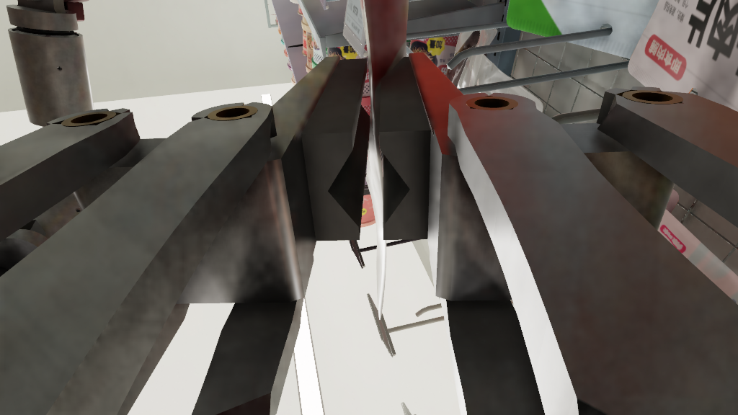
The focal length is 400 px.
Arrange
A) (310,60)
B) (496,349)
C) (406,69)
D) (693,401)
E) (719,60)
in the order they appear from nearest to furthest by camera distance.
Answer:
(693,401) < (496,349) < (406,69) < (719,60) < (310,60)

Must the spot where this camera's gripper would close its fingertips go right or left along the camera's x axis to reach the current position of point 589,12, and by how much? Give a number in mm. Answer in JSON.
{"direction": "right", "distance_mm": 152}

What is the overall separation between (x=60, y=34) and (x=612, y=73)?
0.712 metres

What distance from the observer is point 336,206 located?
6.5 centimetres

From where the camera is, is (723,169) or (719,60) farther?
(719,60)

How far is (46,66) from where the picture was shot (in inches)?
21.29

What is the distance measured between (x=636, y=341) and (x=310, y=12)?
728 mm

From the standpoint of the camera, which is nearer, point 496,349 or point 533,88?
point 496,349

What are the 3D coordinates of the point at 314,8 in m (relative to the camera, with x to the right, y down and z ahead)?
(-0.092, -0.337, 0.678)

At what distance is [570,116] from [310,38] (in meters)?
0.934

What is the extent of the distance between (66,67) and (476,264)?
692 millimetres

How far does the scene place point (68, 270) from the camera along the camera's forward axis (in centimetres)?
2.3

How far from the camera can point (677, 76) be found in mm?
212

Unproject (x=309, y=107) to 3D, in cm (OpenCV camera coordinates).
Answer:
(-1.0, -1.7, 6.9)

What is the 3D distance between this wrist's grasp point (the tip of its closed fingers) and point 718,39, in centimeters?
17.3

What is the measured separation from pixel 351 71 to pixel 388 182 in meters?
0.035

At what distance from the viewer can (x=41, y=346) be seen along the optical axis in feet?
0.060

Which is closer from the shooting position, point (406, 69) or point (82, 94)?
point (406, 69)

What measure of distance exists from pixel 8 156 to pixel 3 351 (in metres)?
0.032

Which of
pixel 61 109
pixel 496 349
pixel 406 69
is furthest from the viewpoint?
pixel 61 109

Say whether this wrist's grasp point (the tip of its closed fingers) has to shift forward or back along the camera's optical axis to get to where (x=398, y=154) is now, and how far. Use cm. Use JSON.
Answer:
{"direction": "back", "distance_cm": 5.4}

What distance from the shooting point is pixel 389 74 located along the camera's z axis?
0.302ft

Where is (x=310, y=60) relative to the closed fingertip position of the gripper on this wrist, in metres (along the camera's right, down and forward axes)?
(-0.154, -0.350, 0.926)

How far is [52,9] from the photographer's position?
0.532 meters

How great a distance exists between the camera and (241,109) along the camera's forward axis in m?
0.051

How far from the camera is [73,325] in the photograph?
0.76 inches

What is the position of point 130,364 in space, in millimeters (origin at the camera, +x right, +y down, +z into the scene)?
(-12, 8, 21)
